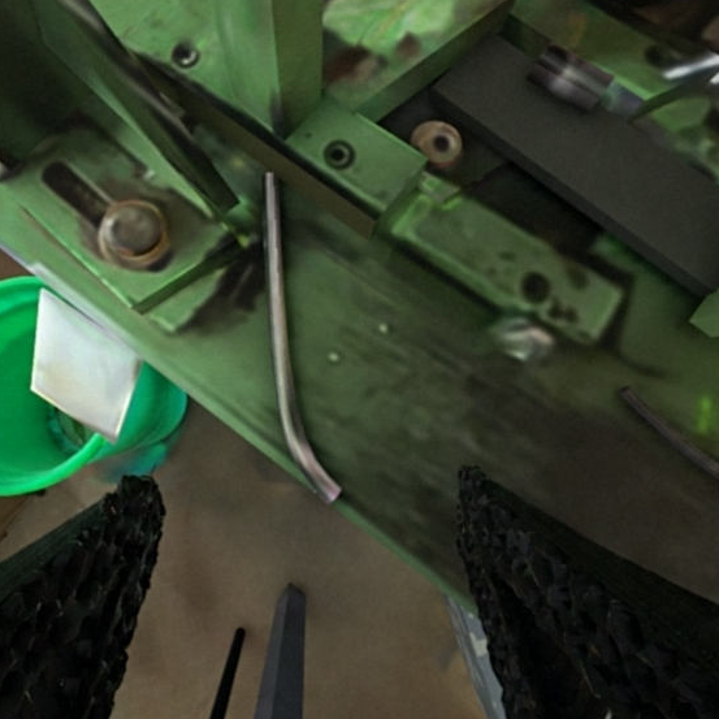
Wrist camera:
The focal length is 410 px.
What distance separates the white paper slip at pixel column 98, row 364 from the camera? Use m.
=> roughly 0.161 metres
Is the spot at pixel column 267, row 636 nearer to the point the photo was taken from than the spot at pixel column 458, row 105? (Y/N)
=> N
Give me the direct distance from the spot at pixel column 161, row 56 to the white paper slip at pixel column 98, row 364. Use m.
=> roughly 0.126 metres
